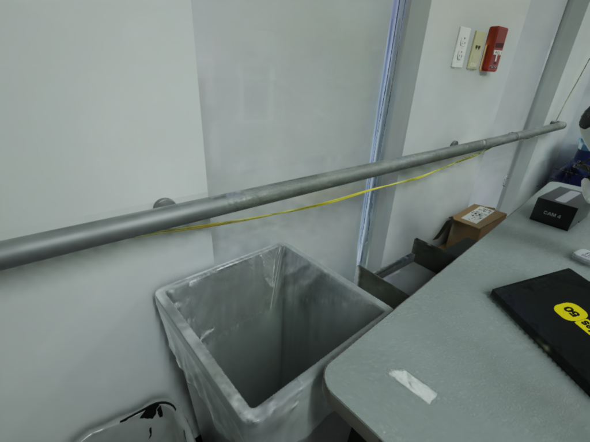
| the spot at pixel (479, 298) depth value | 63.6 centimetres |
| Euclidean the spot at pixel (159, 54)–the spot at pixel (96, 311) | 49.1 centimetres |
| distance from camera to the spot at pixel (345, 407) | 42.0 centimetres |
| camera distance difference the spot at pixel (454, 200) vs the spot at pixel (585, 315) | 89.0 centimetres |
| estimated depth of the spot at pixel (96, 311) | 61.4 centimetres |
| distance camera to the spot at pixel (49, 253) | 45.4 centimetres |
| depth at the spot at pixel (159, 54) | 51.9 centimetres |
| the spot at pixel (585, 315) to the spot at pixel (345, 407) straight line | 45.4 centimetres |
